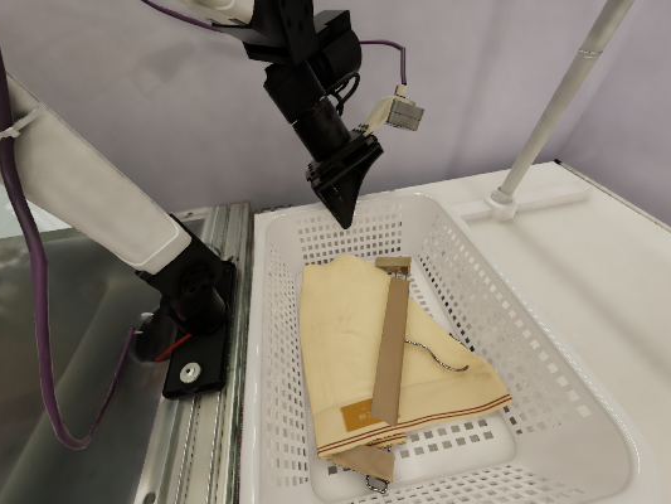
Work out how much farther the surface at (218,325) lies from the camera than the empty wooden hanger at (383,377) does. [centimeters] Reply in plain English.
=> Taking the empty wooden hanger at (383,377) as the reference, the surface at (218,325) is farther away by 6.1 cm.
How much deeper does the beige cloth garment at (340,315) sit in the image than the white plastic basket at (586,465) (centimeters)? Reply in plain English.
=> Compared with the white plastic basket at (586,465), the beige cloth garment at (340,315) is farther from the lens by 16.6 cm.
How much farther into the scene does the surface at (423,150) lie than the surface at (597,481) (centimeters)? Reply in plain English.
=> The surface at (423,150) sits deeper in the scene than the surface at (597,481), by 39.8 cm.
